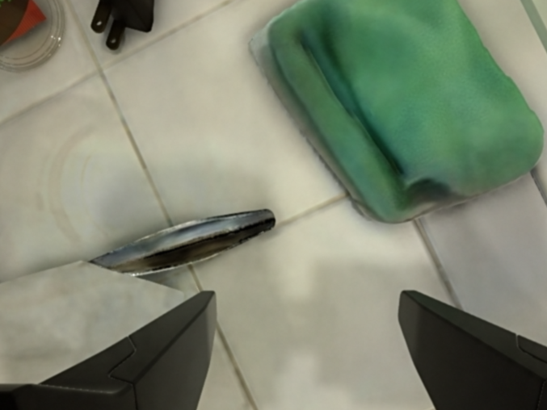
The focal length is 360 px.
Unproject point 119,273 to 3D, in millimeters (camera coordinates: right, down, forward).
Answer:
(-73, 33, 169)

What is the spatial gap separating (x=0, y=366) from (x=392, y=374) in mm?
185

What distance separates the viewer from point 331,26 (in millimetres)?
161

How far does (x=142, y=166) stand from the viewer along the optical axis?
18.3 centimetres

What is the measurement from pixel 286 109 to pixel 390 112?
0.158ft

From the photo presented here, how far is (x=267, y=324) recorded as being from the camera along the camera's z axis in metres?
0.175

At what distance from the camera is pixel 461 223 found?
0.544ft

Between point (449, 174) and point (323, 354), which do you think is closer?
point (449, 174)

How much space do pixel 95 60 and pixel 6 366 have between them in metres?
0.156

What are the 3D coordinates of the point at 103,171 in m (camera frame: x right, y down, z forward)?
(-0.087, -0.017, 0.185)

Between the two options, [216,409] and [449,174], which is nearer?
[449,174]

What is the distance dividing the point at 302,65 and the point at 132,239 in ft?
0.390

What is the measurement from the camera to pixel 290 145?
0.573 feet

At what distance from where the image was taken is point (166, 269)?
17.4cm

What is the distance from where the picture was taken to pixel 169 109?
181mm

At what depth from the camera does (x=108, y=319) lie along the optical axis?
175 mm
